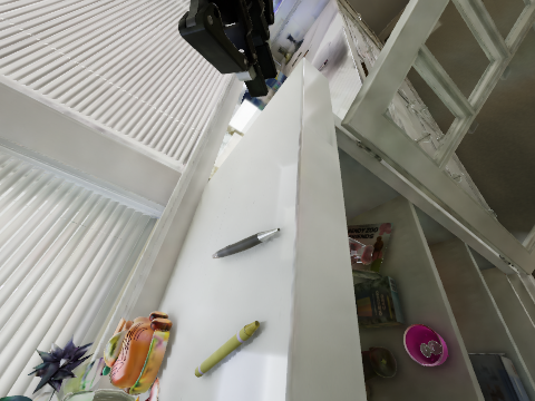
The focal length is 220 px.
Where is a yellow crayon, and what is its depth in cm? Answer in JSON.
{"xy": [220, 357], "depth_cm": 16.8}
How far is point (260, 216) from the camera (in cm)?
23.6
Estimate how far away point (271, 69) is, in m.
0.26
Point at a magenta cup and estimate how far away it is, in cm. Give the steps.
Pixel: (412, 335)
Opposite edges: (412, 358), (438, 333)
Size in the image = √((438 - 412)² + (358 - 333)²) = 36 px
Physical size ≈ 6.1 cm
Distance = focal length × physical size / size in the image = 220 × 6.1 / 36 = 37.3 cm
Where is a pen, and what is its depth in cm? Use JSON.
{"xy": [256, 241], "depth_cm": 19.9}
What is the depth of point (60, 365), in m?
0.20
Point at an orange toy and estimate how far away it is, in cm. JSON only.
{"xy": [137, 342], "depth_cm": 28.5}
